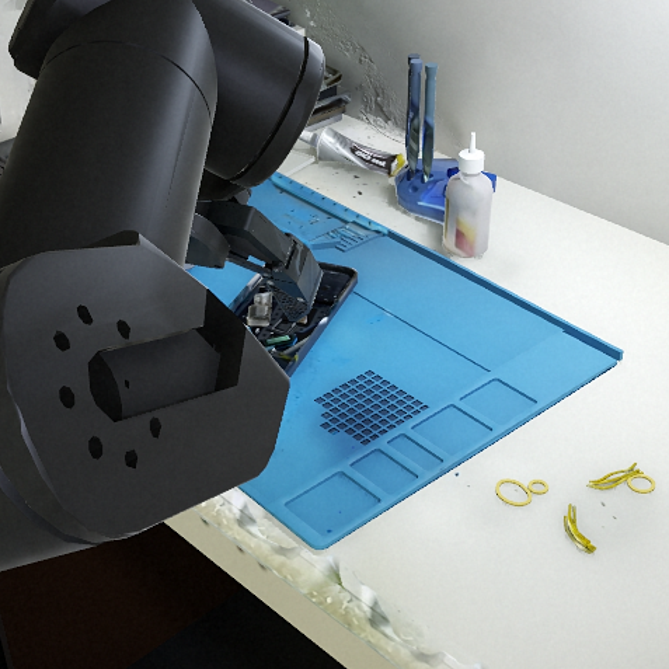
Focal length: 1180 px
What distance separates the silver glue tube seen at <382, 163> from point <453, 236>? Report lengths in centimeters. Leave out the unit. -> 17.8
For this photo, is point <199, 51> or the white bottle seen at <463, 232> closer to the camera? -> point <199, 51>
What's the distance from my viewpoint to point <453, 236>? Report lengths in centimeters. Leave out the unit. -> 97.2
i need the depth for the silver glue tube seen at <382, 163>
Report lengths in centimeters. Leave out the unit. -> 112.0
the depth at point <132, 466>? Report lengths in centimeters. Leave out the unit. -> 30.5
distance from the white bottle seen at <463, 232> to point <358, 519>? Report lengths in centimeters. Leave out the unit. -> 32.9
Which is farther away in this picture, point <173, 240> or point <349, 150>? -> point <349, 150>
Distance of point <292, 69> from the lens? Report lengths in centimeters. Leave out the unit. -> 51.6
